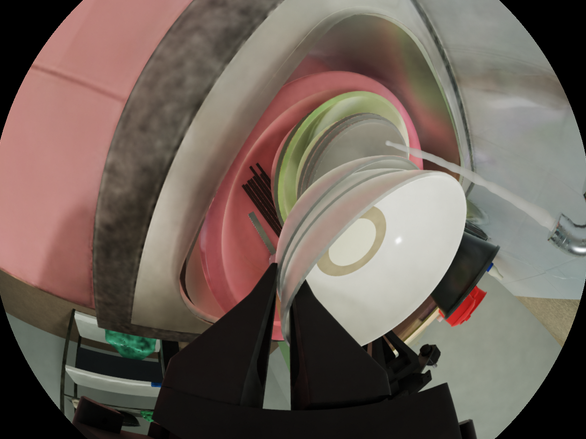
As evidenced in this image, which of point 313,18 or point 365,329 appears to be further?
point 365,329

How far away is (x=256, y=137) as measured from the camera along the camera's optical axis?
0.140 m

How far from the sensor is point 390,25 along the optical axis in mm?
103

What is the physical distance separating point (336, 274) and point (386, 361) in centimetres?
19.2

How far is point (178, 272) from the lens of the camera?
134 mm

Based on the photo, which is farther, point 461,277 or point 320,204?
point 461,277

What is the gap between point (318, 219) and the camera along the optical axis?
0.086 metres

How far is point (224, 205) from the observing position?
14.5 cm

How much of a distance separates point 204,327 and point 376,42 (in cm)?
33.8

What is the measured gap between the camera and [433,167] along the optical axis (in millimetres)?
315

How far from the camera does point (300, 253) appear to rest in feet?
0.263

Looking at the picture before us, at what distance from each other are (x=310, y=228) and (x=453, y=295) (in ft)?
1.490

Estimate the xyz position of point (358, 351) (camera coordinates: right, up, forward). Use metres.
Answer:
(0.017, -0.034, 0.044)

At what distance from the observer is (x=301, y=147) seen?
223mm

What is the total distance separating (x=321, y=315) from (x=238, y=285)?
17.3 centimetres

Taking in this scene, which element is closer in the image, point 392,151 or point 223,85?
point 223,85

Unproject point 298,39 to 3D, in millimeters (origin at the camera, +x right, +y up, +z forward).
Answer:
(4, 99, 84)
